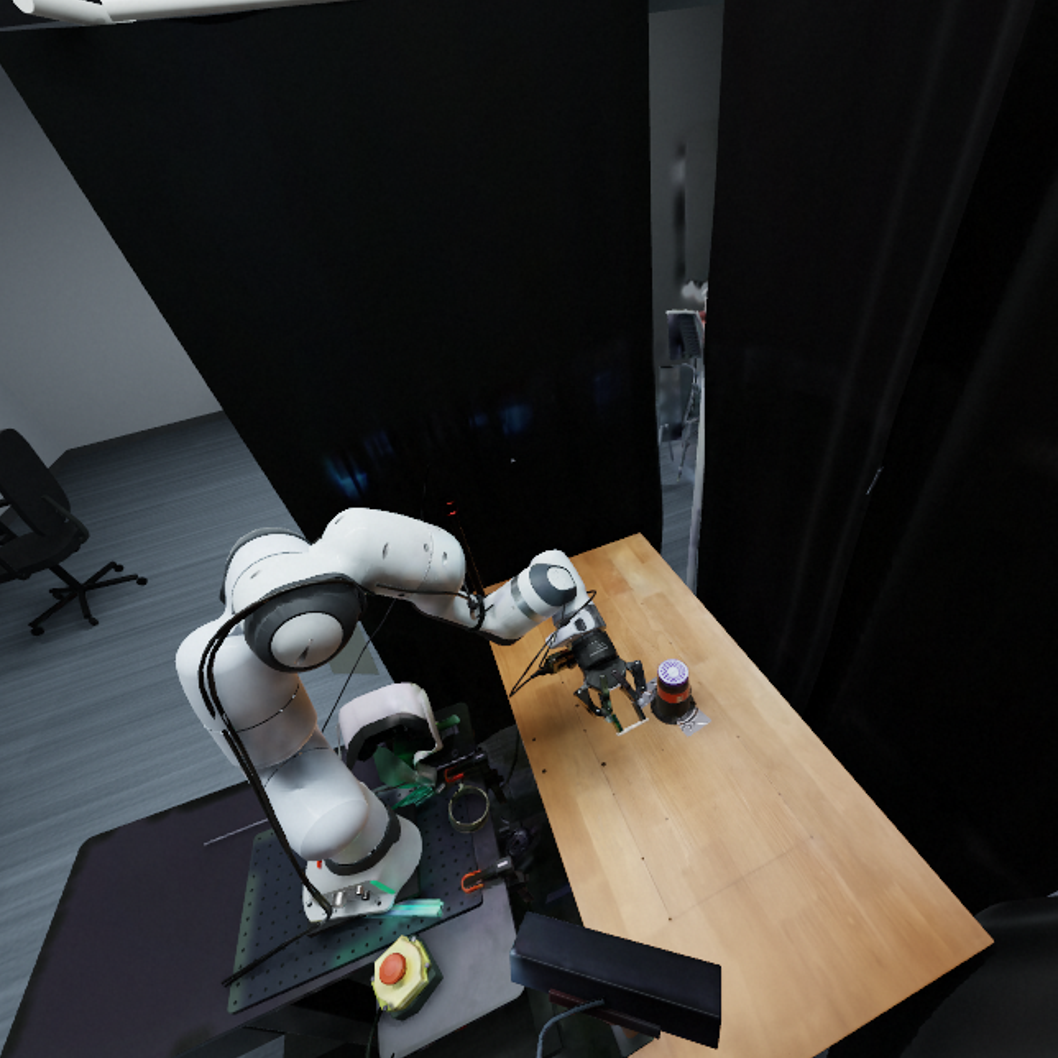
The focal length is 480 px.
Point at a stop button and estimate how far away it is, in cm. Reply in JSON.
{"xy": [403, 993], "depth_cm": 76.1}
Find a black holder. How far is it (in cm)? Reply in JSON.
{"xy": [679, 710], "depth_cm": 107.5}
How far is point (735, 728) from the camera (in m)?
1.064
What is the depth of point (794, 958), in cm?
76.7
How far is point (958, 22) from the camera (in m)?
0.590
